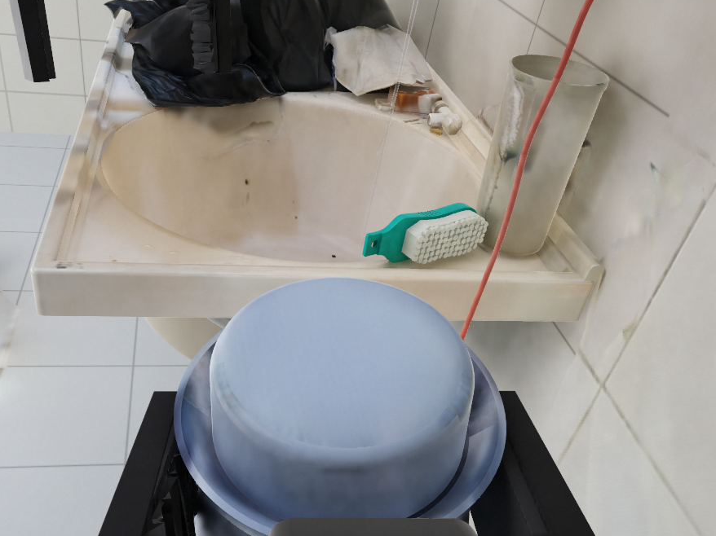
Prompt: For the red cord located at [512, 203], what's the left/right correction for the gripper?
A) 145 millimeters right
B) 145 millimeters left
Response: A)

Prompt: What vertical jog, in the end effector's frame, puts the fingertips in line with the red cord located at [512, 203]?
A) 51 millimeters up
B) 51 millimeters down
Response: B)

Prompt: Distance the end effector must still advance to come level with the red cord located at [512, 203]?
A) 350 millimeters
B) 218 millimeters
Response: A)

